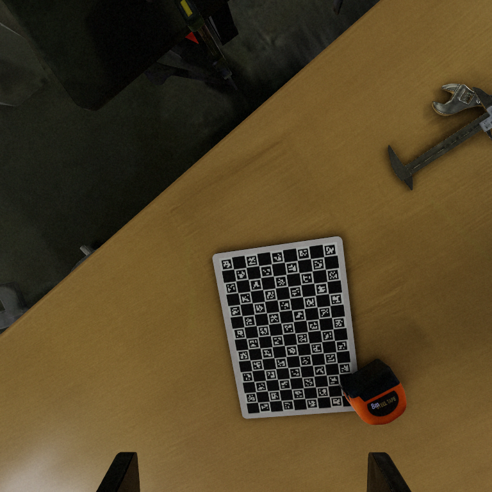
Q: Determine if the end effector, advanced 200 millimeters along its pointing direction, would still be short of the tape measure near x=378, y=387. Write 1 for yes and 0 for no.
A: 1
Q: Estimate the gripper-frame move that brings the fingertips to the spot at pixel x=282, y=259. [millimetres] Count left and up and forward as positive.
A: (-54, 24, 381)
Q: To center the spot at pixel x=315, y=249 on the gripper's axis, what sideways and vertical motion is required (millimetres)? Positive means left and up.
A: (-104, 40)
Q: How close are the fingertips to the spot at pixel x=244, y=341, distance-wise (millimetres)?
A: 418
